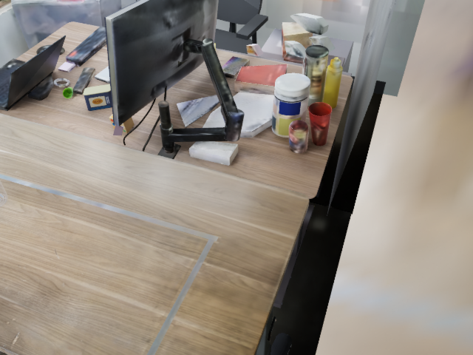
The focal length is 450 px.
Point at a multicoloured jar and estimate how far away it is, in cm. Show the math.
Location: (295, 136)
Opposite edges: (298, 119), (298, 153)
Apparent size = 153 - 119 = 34 px
Actual size: about 11.8 cm
Distance = focal length * actual size / apparent size = 450 * 11.8 / 34 = 156.2 cm
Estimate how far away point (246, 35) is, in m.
2.459
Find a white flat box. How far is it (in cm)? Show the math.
Location: (213, 151)
Opposite edges: (189, 149), (236, 155)
Apparent size = sqrt((236 - 189)^2 + (155 - 149)^2) = 47 px
Actual size: about 16.3 cm
Distance = focal length * actual size / apparent size = 450 * 16.3 / 47 = 156.1 cm
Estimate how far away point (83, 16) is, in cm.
267.8
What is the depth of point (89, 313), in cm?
112.2
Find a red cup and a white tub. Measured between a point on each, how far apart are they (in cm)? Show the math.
Red cup: at (316, 114), depth: about 158.7 cm
White tub: at (295, 99), depth: about 153.3 cm
Gap in the image plane: about 9.2 cm
Depth gap = 158.7 - 153.3 = 5.4 cm
Total distance = sqrt(gap in the image plane^2 + depth gap^2) = sqrt(9.2^2 + 5.4^2) = 10.7 cm
